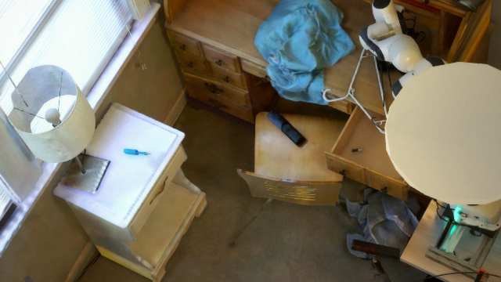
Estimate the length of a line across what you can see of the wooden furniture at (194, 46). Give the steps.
True span ≈ 36.4 cm
Edges: (167, 35), (241, 66)
Span in pixels = √((241 - 167)² + (66 - 35)²) = 80 px
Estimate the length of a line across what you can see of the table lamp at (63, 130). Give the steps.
True span ≈ 27.4 cm
Edges: (33, 153), (92, 109)
Span in pixels = √((92 - 33)² + (153 - 109)²) = 74 px
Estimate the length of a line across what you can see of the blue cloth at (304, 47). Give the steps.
True span ≈ 36.2 cm
Edges: (260, 25), (334, 63)
Span in pixels = √((334 - 260)² + (63 - 25)²) = 83 px
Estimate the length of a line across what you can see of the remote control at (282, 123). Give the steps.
True span ≈ 22.0 cm
Edges: (270, 111), (304, 145)
Span in pixels = √((304 - 270)² + (145 - 111)²) = 48 px
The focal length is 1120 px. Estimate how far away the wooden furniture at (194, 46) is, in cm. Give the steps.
Distance = focal length × true span / span in pixels = 1120 × 36.4 / 80 = 509.6 cm
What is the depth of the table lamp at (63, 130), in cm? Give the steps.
Distance = focal length × true span / span in pixels = 1120 × 27.4 / 74 = 414.7 cm
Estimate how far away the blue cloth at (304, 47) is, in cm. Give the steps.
Distance = focal length × true span / span in pixels = 1120 × 36.2 / 83 = 488.5 cm
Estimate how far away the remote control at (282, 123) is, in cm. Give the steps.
Distance = focal length × true span / span in pixels = 1120 × 22.0 / 48 = 513.3 cm
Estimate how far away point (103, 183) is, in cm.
453.3
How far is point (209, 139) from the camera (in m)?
5.380
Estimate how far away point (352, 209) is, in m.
5.039
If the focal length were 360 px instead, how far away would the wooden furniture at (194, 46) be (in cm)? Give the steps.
Distance = focal length × true span / span in pixels = 360 × 36.4 / 80 = 163.8 cm
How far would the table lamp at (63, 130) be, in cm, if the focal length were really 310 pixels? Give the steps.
Distance = focal length × true span / span in pixels = 310 × 27.4 / 74 = 114.8 cm
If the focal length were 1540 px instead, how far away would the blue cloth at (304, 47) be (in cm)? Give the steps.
Distance = focal length × true span / span in pixels = 1540 × 36.2 / 83 = 671.7 cm
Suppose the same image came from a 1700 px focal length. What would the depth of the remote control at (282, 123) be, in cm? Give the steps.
Distance = focal length × true span / span in pixels = 1700 × 22.0 / 48 = 779.2 cm
